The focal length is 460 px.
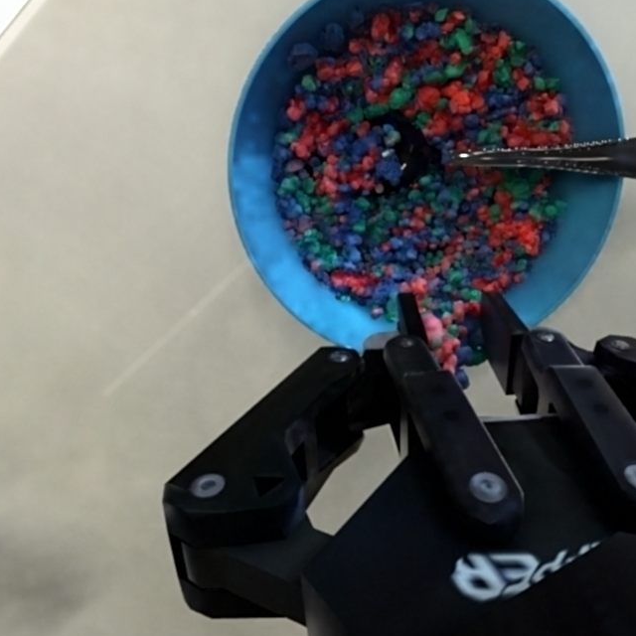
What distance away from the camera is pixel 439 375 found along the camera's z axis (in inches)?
3.97

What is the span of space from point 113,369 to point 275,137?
0.629ft

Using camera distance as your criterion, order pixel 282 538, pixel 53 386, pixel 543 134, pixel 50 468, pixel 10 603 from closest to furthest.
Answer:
1. pixel 282 538
2. pixel 543 134
3. pixel 53 386
4. pixel 50 468
5. pixel 10 603

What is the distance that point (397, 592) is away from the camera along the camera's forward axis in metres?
0.066

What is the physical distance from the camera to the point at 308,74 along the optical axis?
8.19 inches

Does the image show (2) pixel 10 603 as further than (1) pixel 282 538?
Yes

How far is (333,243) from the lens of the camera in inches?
9.55

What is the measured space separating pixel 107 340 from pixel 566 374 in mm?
286

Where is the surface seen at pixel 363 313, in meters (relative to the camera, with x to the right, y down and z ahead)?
(0.026, -0.003, 0.249)

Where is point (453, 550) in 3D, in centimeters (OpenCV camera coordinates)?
(2.1, 3.4, 7.0)

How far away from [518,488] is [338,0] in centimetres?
18.7

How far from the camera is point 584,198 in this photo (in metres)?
0.206

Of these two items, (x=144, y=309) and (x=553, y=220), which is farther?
(x=144, y=309)

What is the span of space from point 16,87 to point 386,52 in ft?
0.636

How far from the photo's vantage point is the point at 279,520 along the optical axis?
81 mm

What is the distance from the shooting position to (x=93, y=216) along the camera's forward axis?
0.284 m

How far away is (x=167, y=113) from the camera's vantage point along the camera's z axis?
25.7 centimetres
